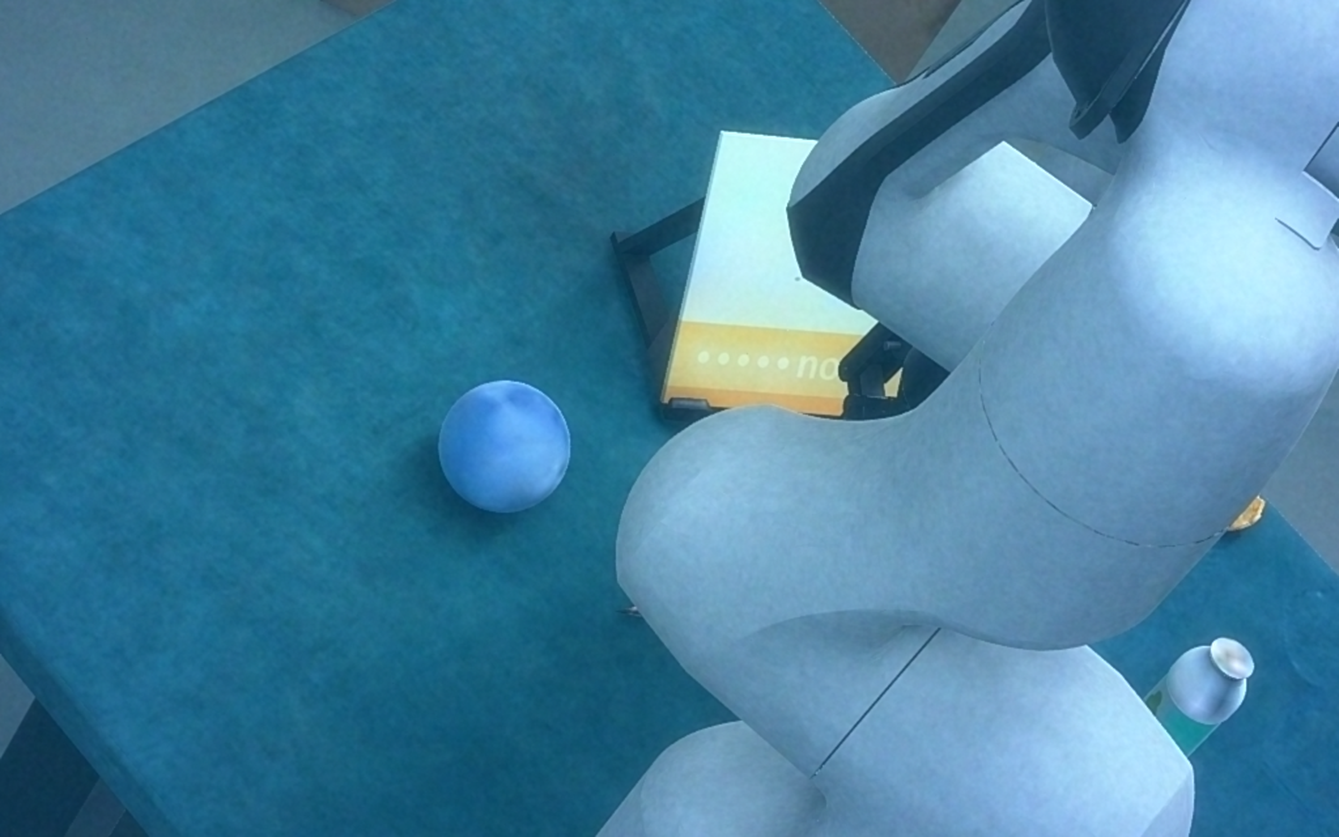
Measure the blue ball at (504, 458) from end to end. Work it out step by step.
True size ≈ 6.5 cm
Edge pixels: (504, 380), (504, 512)
Size in pixels = 512 − 380 = 132 px
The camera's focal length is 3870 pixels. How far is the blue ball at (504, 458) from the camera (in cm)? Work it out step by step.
Depth = focal length × true size ÷ size in pixels = 3870 × 6.5 ÷ 132 = 190.6 cm
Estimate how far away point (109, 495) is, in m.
1.848
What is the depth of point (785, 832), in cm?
154.1
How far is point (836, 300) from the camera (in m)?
2.059
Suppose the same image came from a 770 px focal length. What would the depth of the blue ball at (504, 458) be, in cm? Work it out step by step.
Depth = focal length × true size ÷ size in pixels = 770 × 6.5 ÷ 132 = 37.9 cm
